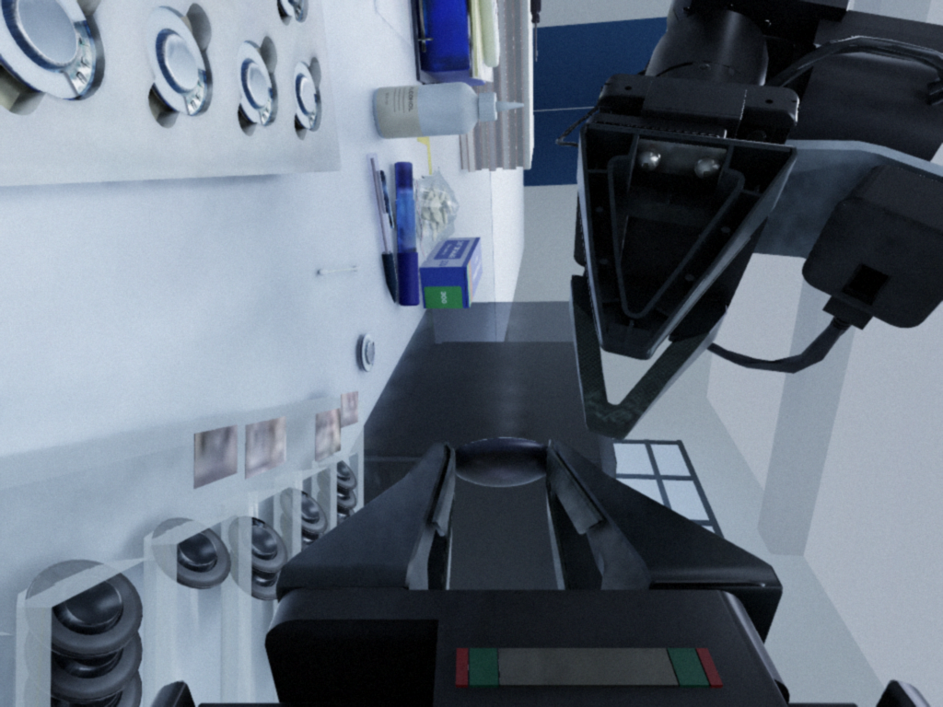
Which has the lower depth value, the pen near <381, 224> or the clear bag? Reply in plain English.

Looking at the pen near <381, 224> and the clear bag, what sits nearer the lens is the pen.

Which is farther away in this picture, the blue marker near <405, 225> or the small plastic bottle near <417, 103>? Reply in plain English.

From the camera's viewpoint, the farther of the blue marker near <405, 225> and the small plastic bottle near <417, 103> is the blue marker.

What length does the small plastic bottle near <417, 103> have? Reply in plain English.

The estimated length of the small plastic bottle near <417, 103> is 0.09 m.

